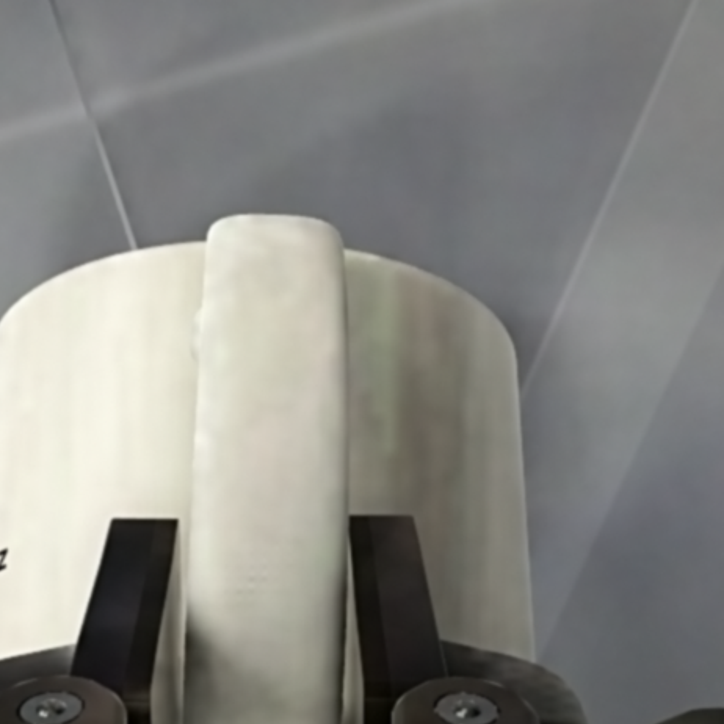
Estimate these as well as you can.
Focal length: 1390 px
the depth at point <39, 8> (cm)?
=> 25.4
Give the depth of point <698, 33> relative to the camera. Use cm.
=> 26.1
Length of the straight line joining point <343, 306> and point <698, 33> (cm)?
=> 13.9
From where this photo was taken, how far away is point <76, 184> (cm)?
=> 26.2
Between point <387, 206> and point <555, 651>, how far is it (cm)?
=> 10.0
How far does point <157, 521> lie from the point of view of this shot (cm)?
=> 15.2
